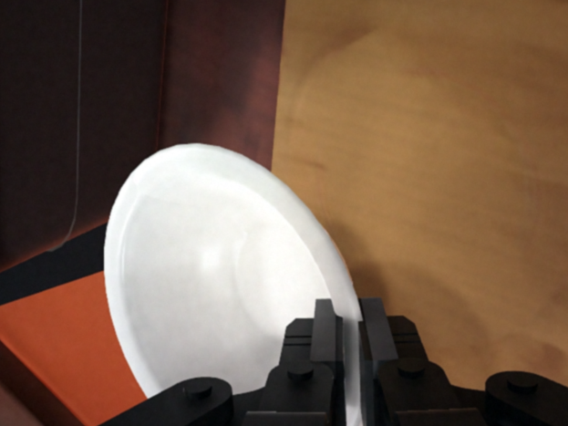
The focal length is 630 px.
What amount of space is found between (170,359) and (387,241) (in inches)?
5.19

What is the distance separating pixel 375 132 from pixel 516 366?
119 millimetres

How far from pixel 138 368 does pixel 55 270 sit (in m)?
0.759

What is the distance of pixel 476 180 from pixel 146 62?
20.2 cm

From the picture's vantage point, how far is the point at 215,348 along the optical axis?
8.06 inches

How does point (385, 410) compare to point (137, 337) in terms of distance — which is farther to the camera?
point (137, 337)

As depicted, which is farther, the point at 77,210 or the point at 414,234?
the point at 77,210

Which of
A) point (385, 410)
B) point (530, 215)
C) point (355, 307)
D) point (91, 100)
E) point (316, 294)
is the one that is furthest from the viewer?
point (91, 100)

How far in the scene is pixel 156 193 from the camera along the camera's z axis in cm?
17.9

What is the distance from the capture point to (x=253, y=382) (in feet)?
0.647

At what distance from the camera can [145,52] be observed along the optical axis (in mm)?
358

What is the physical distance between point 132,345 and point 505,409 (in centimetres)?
12.8

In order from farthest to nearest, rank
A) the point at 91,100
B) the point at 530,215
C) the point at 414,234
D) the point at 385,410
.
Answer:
the point at 91,100 > the point at 414,234 > the point at 530,215 > the point at 385,410

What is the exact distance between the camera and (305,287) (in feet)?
0.614

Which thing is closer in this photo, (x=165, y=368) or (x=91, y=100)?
(x=165, y=368)

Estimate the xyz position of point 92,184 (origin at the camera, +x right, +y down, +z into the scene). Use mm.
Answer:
(-109, -16, 359)

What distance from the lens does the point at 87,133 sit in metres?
0.343

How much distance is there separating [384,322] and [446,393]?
3.4cm

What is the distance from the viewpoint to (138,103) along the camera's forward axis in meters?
0.367

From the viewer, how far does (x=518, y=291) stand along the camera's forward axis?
26.0 centimetres

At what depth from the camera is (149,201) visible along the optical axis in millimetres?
182

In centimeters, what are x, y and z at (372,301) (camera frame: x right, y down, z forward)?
(2.1, 2.1, 15.2)

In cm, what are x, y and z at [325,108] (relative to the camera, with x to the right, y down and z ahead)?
(2.0, -5.0, 30.1)
